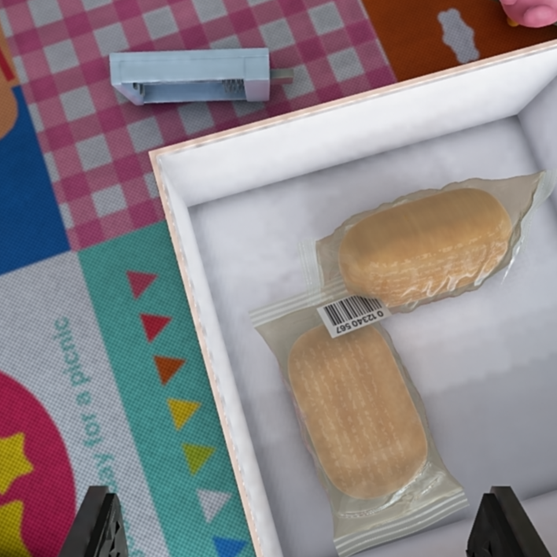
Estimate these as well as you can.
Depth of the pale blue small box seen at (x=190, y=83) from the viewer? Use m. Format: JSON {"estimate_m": 0.257}
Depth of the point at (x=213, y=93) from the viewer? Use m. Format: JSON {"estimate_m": 0.258}
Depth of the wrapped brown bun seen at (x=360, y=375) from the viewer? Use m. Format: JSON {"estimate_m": 0.200}
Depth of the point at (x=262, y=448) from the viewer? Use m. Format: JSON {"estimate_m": 0.230}
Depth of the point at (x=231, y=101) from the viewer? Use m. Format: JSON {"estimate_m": 0.263}
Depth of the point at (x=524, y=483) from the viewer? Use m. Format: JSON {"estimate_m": 0.230}
